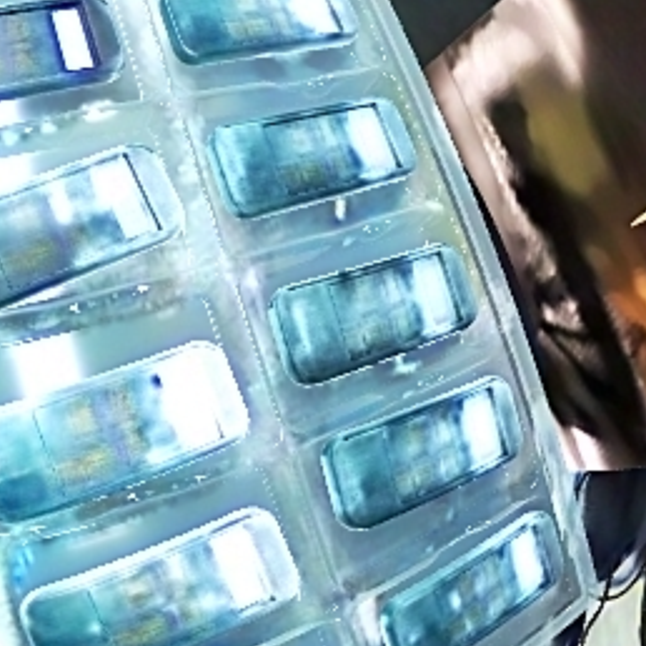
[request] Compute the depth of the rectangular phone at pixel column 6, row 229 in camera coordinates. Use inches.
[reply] roughly 10.9 inches
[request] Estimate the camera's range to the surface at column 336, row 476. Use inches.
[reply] roughly 13.1 inches
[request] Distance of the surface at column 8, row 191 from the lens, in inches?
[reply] roughly 10.9 inches
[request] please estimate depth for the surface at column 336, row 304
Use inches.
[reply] roughly 13.8 inches
